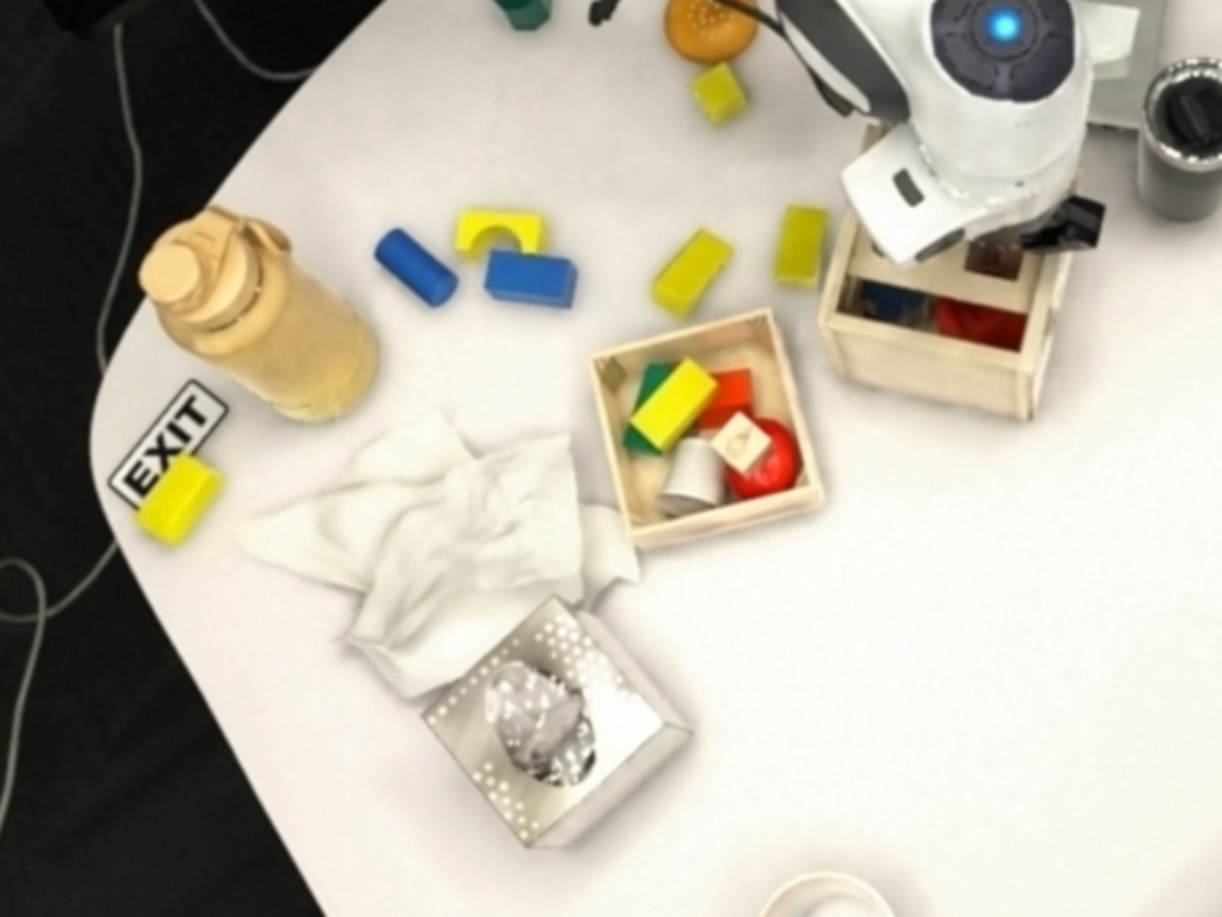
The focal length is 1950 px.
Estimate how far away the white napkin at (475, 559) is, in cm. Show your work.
Real size ≈ 18.9 cm
Edges: (348, 641), (576, 496)
Size in the image = √((576 - 348)² + (641 - 496)²) = 270 px
Depth = focal length × real size / size in the image = 1950 × 18.9 / 270 = 136.5 cm
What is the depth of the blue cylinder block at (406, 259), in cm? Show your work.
Real size ≈ 6.6 cm
Edges: (381, 238), (449, 296)
Size in the image = √((449 - 381)² + (296 - 238)²) = 89 px
Depth = focal length × real size / size in the image = 1950 × 6.6 / 89 = 144.6 cm
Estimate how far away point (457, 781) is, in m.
1.34
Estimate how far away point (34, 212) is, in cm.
231.9
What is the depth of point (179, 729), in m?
2.11
